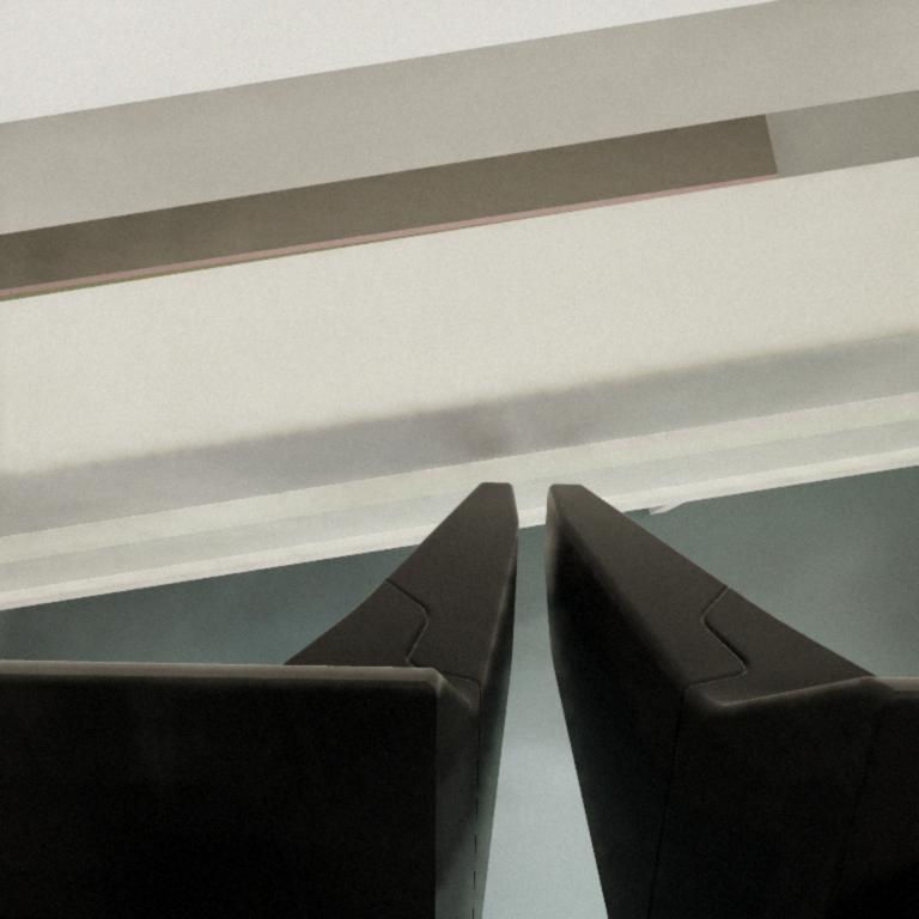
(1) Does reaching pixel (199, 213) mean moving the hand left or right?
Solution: Left
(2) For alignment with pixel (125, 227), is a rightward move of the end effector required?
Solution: No
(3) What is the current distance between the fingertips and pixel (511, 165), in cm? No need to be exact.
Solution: 7cm
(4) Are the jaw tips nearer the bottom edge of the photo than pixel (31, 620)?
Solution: No
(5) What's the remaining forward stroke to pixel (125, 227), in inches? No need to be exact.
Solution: 2in
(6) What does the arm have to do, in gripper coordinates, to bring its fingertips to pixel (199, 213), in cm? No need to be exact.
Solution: Left: 5cm / up: 3cm / forward: 6cm
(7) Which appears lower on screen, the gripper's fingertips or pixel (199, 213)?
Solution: The gripper's fingertips
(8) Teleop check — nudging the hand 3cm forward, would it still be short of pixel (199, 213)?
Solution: Yes
